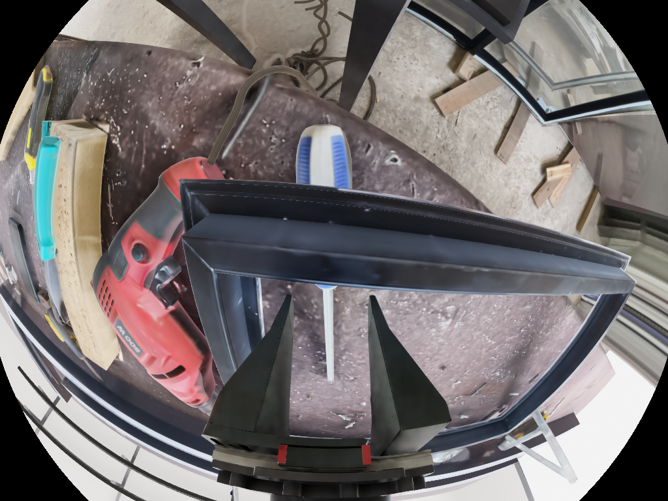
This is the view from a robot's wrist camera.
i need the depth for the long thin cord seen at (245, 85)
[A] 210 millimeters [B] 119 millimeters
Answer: B
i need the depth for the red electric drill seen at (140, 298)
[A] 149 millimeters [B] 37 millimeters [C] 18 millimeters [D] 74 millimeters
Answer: A
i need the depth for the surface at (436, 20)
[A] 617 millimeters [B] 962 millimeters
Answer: A
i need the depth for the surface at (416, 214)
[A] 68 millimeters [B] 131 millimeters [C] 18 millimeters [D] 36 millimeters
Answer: B
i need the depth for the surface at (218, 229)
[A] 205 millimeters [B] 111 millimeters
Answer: B
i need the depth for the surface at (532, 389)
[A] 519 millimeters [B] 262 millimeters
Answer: B
